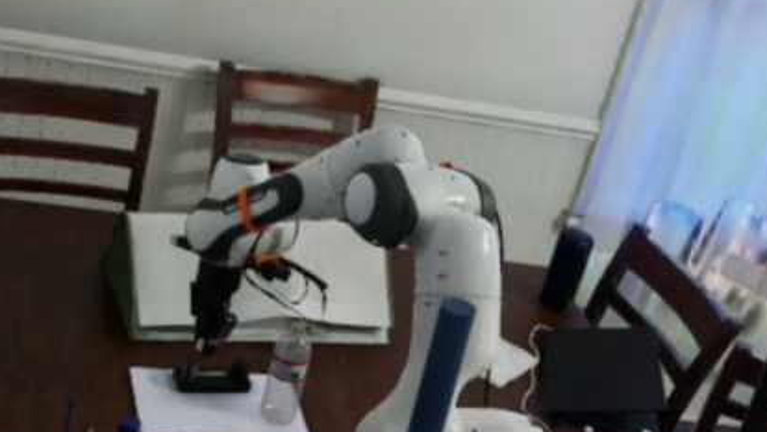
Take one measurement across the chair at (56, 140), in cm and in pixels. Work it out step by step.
True size: about 26.6 cm
Edges: (50, 194), (64, 81)
Apparent size = sqrt((64 - 50)^2 + (194 - 81)^2) = 114 px
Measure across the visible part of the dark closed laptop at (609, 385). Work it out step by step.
True size: about 22.3 cm
Edges: (546, 387), (662, 385)
Apparent size = sqrt((662 - 546)^2 + (387 - 385)^2) = 116 px
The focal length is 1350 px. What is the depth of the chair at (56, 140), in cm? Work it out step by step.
Distance = focal length * true size / apparent size = 1350 * 26.6 / 114 = 315.0 cm
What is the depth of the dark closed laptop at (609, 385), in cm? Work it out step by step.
Distance = focal length * true size / apparent size = 1350 * 22.3 / 116 = 259.5 cm
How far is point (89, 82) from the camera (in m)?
3.446
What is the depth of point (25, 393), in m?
2.311
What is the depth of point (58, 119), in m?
3.483
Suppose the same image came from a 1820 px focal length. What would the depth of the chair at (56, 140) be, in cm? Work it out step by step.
Distance = focal length * true size / apparent size = 1820 * 26.6 / 114 = 424.7 cm
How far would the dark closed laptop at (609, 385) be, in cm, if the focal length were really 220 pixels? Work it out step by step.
Distance = focal length * true size / apparent size = 220 * 22.3 / 116 = 42.3 cm
